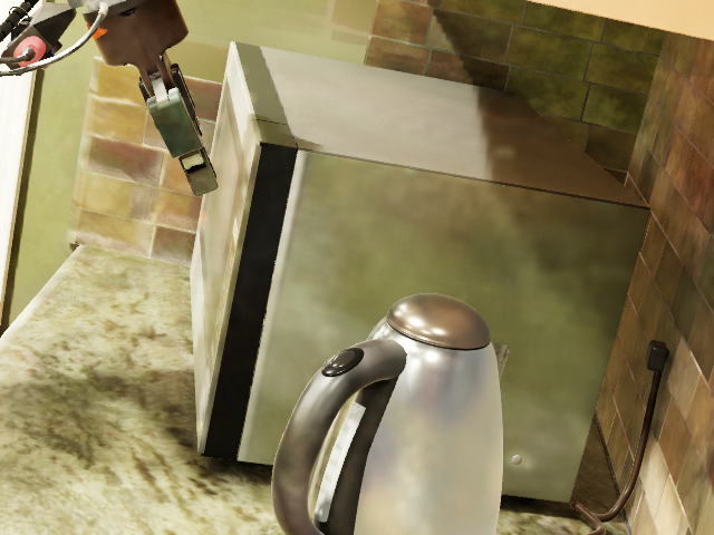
The electrical appliance seen at (653, 354) is at a depth of 129 cm.
From where the picture was taken, the spot at pixel (74, 247) is about 179 cm away.
Comparing the spot at pixel (482, 220) and the spot at pixel (244, 23), the smaller distance from the camera belongs to the spot at pixel (482, 220).
The camera sees the spot at pixel (531, 207) at a depth of 120 cm.
As the crow flies, the electrical appliance seen at (653, 354) to the spot at pixel (244, 23) is 70 cm.
